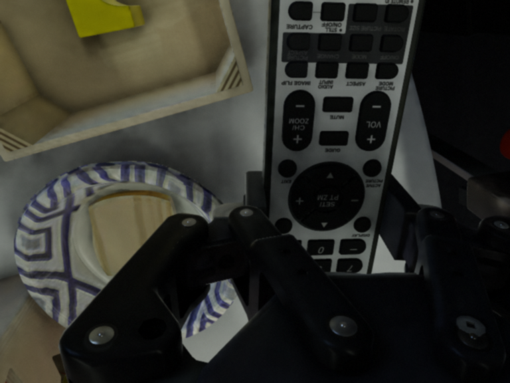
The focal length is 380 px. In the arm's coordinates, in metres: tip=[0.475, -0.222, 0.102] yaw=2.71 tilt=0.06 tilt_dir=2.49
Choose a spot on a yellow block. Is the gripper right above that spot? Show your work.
Yellow block: at (110, 19)
Where the gripper would land: (283, 125)
Offset right in the picture ≈ -0.097 m
Offset up in the picture ≈ 0.065 m
Picture right, in the arm's axes = (cos(yaw), sin(yaw)) = (cos(2.71), sin(2.71)) = (-0.908, 0.418)
Picture up, in the arm's axes = (-sin(yaw), cos(yaw)) = (-0.418, -0.908)
Move = offset right × picture right + offset up × picture up = -0.097 × (-0.908, 0.418) + 0.065 × (-0.418, -0.908) = (0.061, -0.100) m
Target = tip + move = (0.475, -0.222) + (0.061, -0.100) = (0.536, -0.322) m
Length of the move = √(0.061² + (-0.100)²) = 0.117 m
Lined up (within 0.02 m)? 0.117 ≥ 0.02, so no
